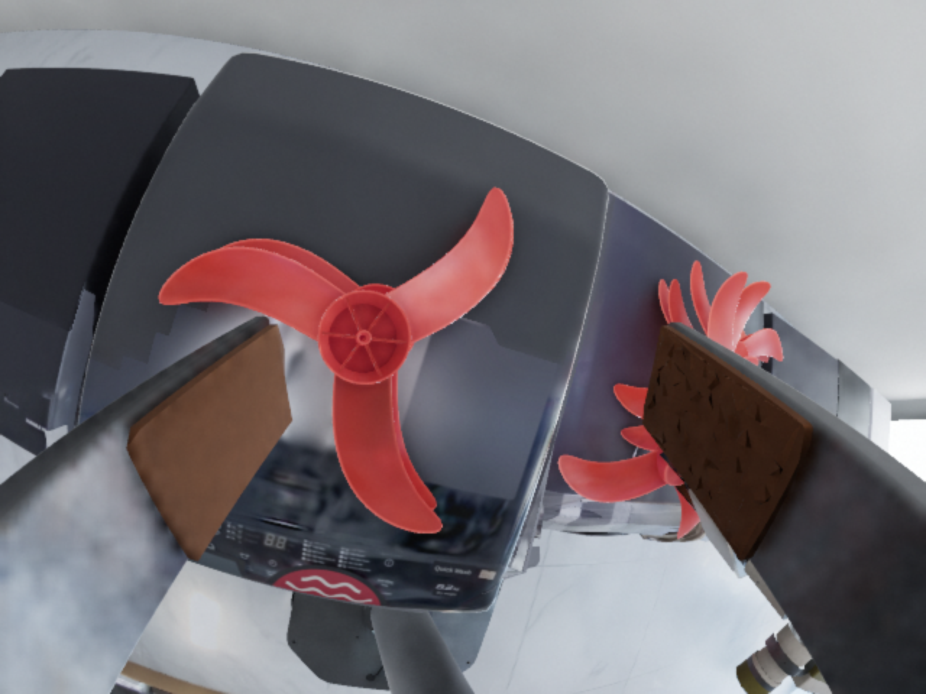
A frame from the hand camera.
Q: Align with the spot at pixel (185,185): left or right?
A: Left.
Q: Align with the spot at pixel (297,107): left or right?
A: Left.
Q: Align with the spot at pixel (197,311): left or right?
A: Left.
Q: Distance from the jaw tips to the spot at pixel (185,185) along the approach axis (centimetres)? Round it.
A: Close to 29 centimetres.
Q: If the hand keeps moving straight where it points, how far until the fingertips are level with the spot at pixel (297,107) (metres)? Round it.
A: 0.35 metres more.
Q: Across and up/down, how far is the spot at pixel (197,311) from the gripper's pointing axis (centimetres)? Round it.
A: You'd move 26 centimetres left and 4 centimetres down.
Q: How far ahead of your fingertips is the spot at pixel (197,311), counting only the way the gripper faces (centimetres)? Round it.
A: I'd say 25 centimetres.
